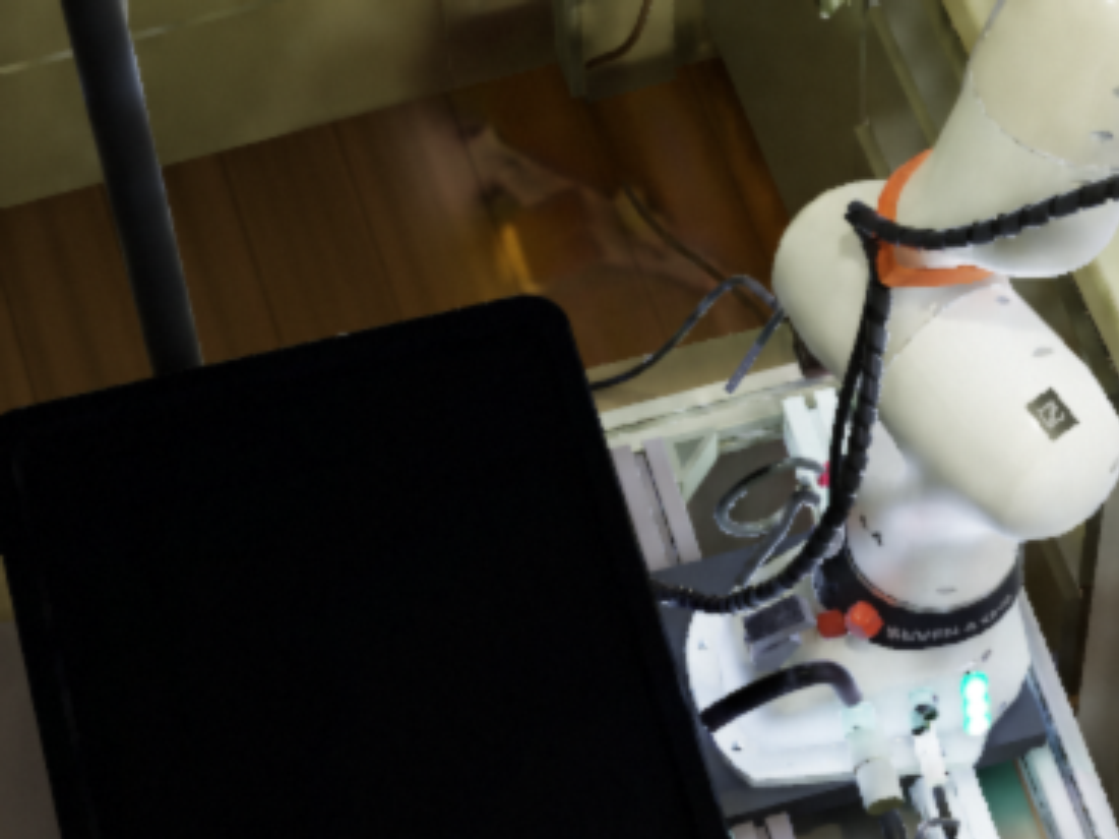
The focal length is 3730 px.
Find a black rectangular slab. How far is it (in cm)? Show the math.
Pixel: (260, 687)
Endpoints: (48, 778), (664, 624)
Apparent span = √((664 − 48)² + (778 − 624)²) = 635 px
Actual span ≈ 38.8 cm
Distance = focal length × actual span / apparent span = 3730 × 38.8 / 635 = 227.9 cm
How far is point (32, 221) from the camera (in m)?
3.878
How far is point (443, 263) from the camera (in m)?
3.848
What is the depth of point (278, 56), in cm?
382.7
